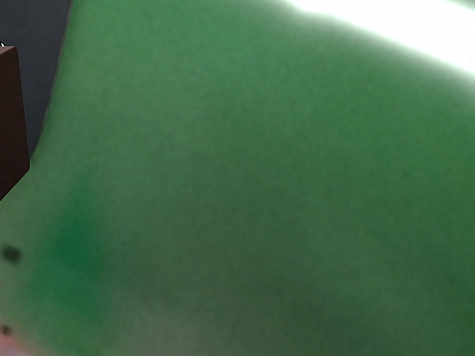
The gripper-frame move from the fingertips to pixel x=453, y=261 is 5.0 cm to the right, 6.3 cm down and 5.1 cm forward.
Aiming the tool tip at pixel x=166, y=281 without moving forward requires 3.3 cm to the left and 7.4 cm down.
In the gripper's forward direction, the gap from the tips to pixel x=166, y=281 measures 5.9 cm.
